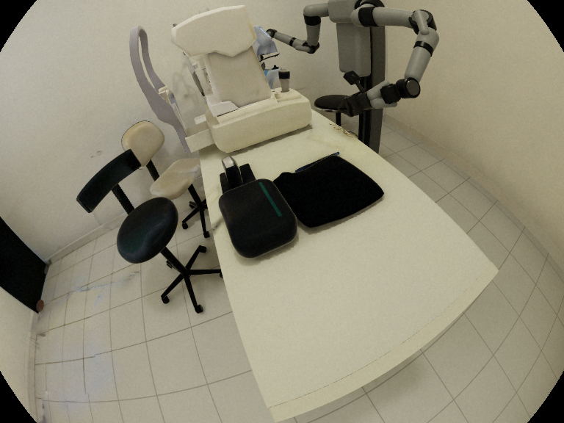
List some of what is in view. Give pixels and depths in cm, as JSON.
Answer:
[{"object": "black chair", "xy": [149, 230], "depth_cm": 86.3}, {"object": "cream chair", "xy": [181, 181], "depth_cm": 135.1}, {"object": "eye test machine", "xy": [239, 84], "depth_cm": 58.3}, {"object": "black case", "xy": [257, 201], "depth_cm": 44.9}, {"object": "black pouch", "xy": [333, 189], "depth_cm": 48.1}]

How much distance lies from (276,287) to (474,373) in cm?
127.3

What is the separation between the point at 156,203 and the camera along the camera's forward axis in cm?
98.7

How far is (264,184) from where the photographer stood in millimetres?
480

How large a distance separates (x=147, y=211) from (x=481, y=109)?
247.6 centimetres

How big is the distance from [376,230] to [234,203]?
0.296m

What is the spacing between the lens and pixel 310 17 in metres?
0.815

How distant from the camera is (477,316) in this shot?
836mm

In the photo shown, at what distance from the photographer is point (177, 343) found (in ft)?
3.422

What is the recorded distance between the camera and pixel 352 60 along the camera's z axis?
0.864m

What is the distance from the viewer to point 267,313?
0.346 metres

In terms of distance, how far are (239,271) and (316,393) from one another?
25.8cm

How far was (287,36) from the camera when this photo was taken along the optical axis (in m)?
1.077

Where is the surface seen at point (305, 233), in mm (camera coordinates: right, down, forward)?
(47, 44, 449)

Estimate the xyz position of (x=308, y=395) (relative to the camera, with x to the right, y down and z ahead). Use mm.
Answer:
(38, 264, 243)

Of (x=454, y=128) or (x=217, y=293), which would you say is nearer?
(x=217, y=293)

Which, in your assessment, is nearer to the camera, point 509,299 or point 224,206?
point 224,206

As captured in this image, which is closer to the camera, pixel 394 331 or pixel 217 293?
pixel 394 331
